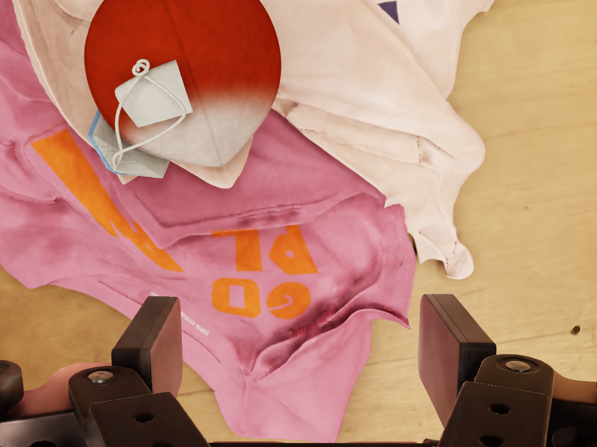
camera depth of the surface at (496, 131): 39 centimeters
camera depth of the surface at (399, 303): 33 centimeters
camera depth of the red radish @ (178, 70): 24 centimeters
